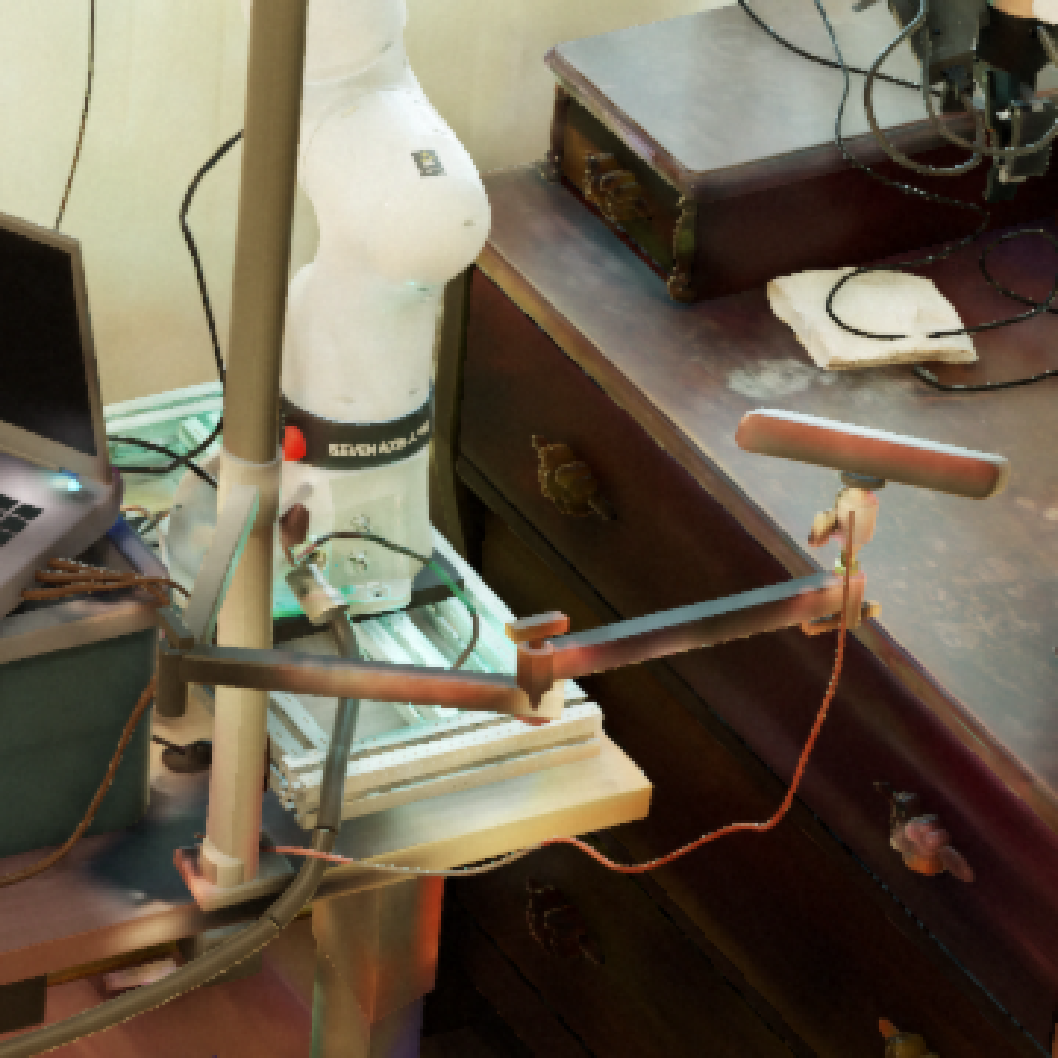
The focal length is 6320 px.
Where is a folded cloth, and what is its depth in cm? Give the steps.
Location: (803, 307)
Endpoints: (784, 322), (957, 313)
Apparent size = sqrt((957 - 784)^2 + (322 - 313)^2) = 173 px
Physical size: about 14.6 cm
Depth = focal length * physical size / apparent size = 6320 * 14.6 / 173 = 533.4 cm
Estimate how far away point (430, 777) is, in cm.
453.8
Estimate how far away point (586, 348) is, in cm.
501.3
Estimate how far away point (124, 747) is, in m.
4.407
